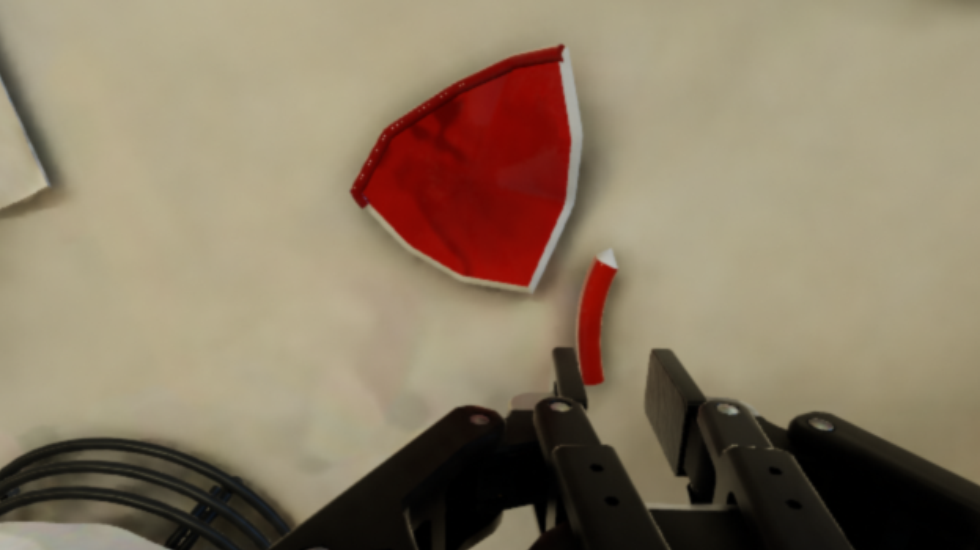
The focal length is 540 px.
The large red mug shard at (491,211) is approximately 64 mm in width.
Measured point to point, the large red mug shard at (491,211) and the black wire rack at (0,489) are 242 mm apart.
Relative to the camera, the large red mug shard at (491,211) sits at a depth of 204 mm.
